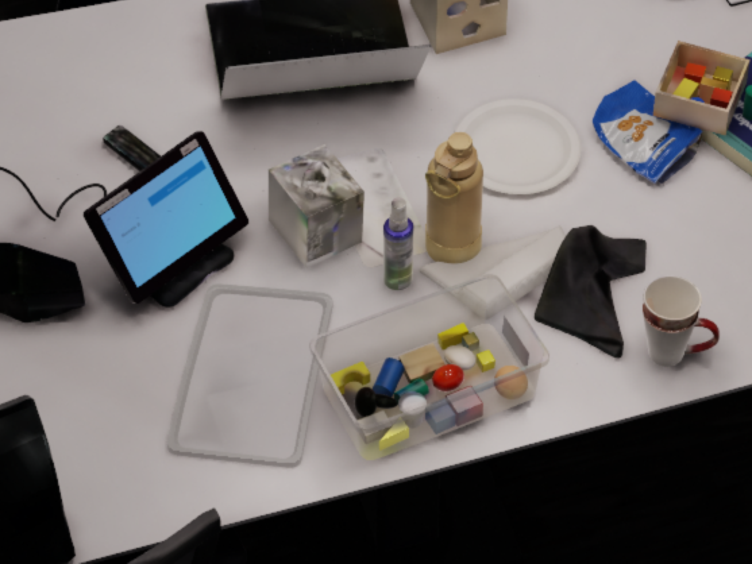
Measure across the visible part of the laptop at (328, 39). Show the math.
True span ≈ 34.7 cm
Edge pixels: (213, 51), (406, 31)
Apparent span = √((406 - 213)² + (51 - 31)²) = 194 px
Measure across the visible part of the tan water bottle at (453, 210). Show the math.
True span ≈ 9.0 cm
Edge pixels: (426, 210), (481, 211)
Apparent span = √((481 - 426)² + (211 - 210)²) = 55 px
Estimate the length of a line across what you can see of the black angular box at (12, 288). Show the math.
True span ≈ 11.6 cm
Edge pixels: (5, 314), (26, 246)
Apparent span = √((26 - 5)² + (314 - 246)²) = 71 px
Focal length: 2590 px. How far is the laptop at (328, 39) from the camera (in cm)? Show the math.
Depth = focal length × true span / apparent span = 2590 × 34.7 / 194 = 463.3 cm
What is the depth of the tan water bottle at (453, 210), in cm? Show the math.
Depth = focal length × true span / apparent span = 2590 × 9.0 / 55 = 423.8 cm
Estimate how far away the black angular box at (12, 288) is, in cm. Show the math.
Depth = focal length × true span / apparent span = 2590 × 11.6 / 71 = 423.2 cm
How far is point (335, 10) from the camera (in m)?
4.688
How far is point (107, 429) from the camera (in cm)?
411.4
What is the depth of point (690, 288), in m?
4.132
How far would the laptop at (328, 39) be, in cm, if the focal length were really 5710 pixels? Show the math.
Depth = focal length × true span / apparent span = 5710 × 34.7 / 194 = 1021.3 cm
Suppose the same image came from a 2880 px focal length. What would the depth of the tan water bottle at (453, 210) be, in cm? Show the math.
Depth = focal length × true span / apparent span = 2880 × 9.0 / 55 = 471.3 cm
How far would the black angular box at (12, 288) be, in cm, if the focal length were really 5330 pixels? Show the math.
Depth = focal length × true span / apparent span = 5330 × 11.6 / 71 = 870.8 cm
